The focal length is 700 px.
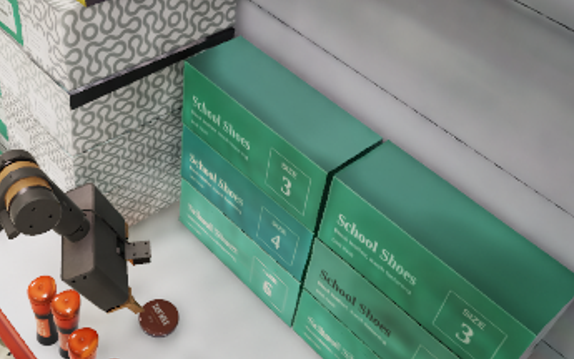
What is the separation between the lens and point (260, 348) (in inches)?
45.14

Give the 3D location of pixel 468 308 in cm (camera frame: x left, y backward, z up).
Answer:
(-21.3, -86.1, -15.2)

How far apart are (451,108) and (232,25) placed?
15.64 inches

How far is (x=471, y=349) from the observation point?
0.888m

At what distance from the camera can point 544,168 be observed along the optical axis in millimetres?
845

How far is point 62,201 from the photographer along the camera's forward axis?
0.809 m

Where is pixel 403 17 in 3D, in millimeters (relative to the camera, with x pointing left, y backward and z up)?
(-143, -888, 202)

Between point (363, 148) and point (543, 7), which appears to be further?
point (363, 148)

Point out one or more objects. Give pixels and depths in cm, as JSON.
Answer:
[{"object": "green shoe box", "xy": [411, 354], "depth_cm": 97.8}]

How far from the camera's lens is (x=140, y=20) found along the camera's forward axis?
975 millimetres

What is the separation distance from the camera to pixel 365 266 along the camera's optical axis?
965 millimetres

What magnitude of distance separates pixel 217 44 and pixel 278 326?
0.477 metres

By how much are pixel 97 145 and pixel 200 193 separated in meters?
0.214

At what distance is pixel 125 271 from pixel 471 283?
0.429 m

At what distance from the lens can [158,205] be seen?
129.7 cm

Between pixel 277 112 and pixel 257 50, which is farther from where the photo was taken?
pixel 257 50

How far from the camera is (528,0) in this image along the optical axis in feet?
2.513

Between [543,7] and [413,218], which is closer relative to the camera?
[543,7]
